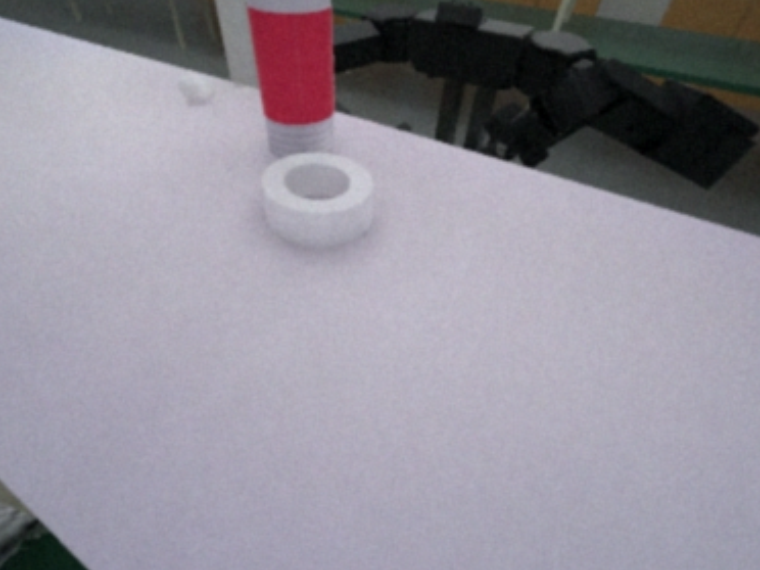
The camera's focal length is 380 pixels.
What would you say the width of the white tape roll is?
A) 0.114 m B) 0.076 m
B

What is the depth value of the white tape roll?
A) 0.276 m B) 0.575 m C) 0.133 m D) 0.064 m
A

